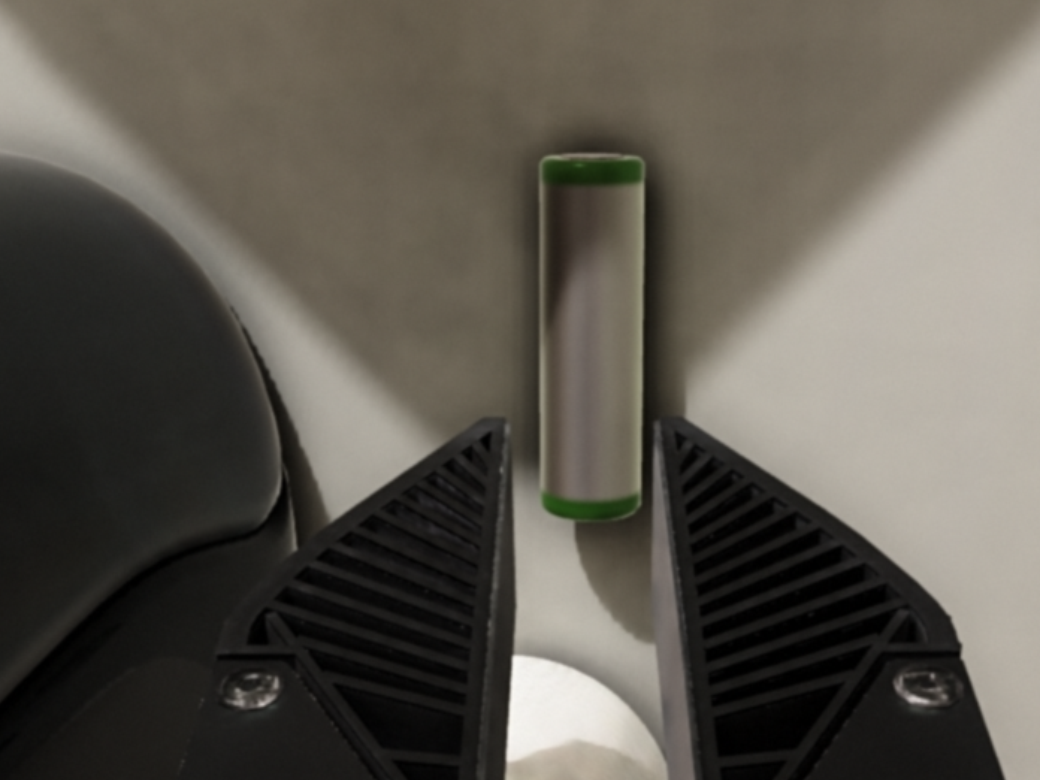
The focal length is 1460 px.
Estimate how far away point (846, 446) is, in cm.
20.3
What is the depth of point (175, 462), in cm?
18.6
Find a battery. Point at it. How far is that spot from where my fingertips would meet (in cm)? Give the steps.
Where the fingertips would meet: at (583, 517), depth ≈ 17.3 cm
Battery: at (601, 187), depth ≈ 19.0 cm
Forward = object depth − fingertip depth = 19.0 − 17.3 = 1.7 cm
Right of the fingertips ≈ 0.3 cm
Down from the fingertips ≈ -4.0 cm
Total distance = √(forward² + right² + down²) = √(1.7² + 0.3² + (-4.0)²) = 4.4 cm
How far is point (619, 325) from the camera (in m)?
0.194
